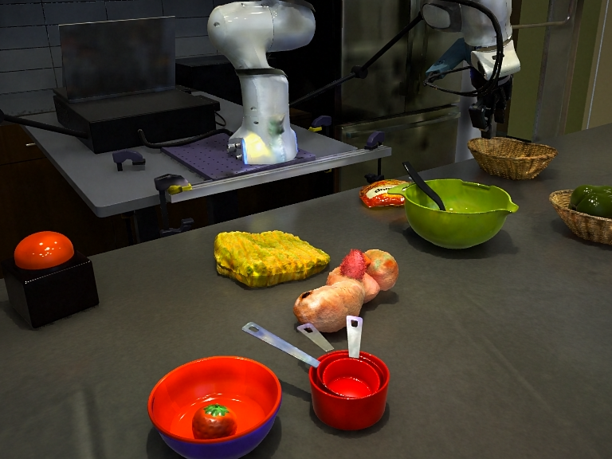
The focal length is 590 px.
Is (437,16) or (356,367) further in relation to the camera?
(437,16)

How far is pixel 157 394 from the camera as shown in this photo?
634 mm

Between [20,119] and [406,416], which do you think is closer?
[406,416]

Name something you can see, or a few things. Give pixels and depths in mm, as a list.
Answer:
- wicker basket [528,160]: 1369 mm
- black spoon [409,170]: 1135 mm
- black box [41,275]: 831 mm
- lime green bowl [468,204]: 1142 mm
- measuring cup [319,383]: 640 mm
- pink plush animal [327,310]: 781 mm

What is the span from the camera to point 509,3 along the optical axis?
105.1 cm

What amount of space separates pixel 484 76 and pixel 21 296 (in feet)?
2.860

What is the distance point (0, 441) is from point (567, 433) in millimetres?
609

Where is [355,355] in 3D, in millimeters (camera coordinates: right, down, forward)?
(58, 146, 683)

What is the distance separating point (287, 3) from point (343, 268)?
705 mm

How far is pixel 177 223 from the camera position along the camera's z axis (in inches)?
112.78

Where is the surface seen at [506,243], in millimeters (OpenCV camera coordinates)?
(369, 26, 1081)

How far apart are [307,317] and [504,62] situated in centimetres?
62.6

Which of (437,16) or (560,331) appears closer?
(560,331)

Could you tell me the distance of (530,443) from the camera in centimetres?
61.3

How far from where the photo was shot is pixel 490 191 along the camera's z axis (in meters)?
1.107

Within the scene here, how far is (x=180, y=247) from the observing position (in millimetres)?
1098

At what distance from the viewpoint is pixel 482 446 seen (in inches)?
24.03

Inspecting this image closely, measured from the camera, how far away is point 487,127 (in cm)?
122.4
